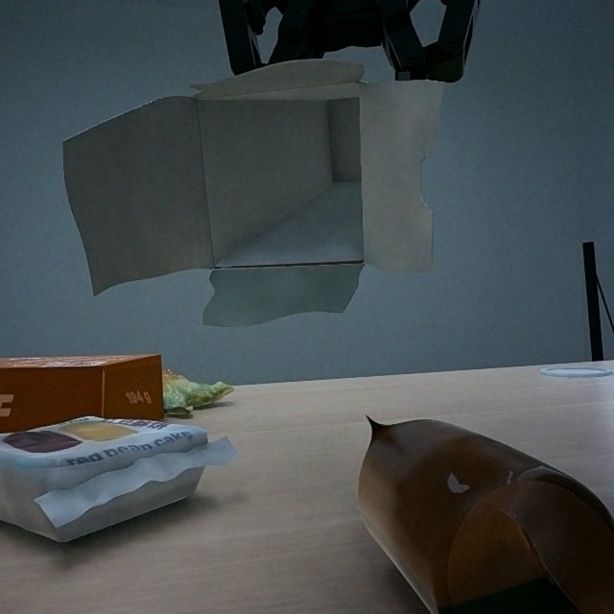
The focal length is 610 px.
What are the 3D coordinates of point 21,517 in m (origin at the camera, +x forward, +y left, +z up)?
(0.230, 0.108, -0.080)

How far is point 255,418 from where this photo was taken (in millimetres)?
466

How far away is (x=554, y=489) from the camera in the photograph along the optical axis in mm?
130

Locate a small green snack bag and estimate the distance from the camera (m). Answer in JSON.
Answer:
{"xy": [195, 395], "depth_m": 0.521}

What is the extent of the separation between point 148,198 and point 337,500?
15.5cm

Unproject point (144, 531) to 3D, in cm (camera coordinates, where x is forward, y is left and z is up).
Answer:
(23.3, 6.2, -8.6)

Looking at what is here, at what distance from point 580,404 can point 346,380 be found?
0.887 feet

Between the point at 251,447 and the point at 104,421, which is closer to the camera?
the point at 104,421

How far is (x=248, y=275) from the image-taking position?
0.188 metres

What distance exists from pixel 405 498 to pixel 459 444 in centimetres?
2.0

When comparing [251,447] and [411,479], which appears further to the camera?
[251,447]

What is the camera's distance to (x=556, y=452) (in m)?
0.330

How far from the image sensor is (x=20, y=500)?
0.226 metres

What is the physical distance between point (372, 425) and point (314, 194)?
164 millimetres

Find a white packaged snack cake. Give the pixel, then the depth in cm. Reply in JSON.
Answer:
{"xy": [81, 474], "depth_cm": 21.8}

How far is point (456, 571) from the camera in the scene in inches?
4.92

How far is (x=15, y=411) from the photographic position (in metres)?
0.398

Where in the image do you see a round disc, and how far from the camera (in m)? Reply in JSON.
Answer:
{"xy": [606, 372], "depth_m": 0.640}

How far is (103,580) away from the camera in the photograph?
0.627ft

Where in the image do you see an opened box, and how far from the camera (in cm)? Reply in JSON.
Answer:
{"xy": [306, 158], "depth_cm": 31.4}

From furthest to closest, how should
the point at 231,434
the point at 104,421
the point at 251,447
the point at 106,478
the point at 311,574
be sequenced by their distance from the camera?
the point at 231,434 → the point at 251,447 → the point at 104,421 → the point at 106,478 → the point at 311,574
